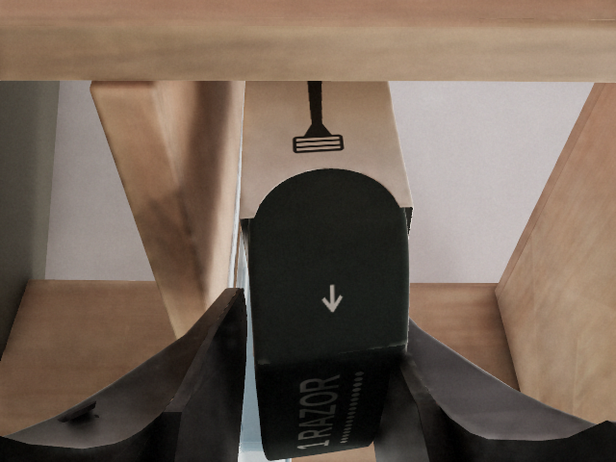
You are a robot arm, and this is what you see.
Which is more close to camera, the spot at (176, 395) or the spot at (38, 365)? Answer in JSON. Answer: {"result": "spot at (176, 395)"}
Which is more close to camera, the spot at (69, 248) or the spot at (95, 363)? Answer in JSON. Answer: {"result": "spot at (95, 363)"}
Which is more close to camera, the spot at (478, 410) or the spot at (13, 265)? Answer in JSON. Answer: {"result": "spot at (478, 410)"}
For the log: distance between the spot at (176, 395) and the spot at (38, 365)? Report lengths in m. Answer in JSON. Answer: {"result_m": 0.445}
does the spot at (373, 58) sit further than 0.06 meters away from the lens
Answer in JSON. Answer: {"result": true}
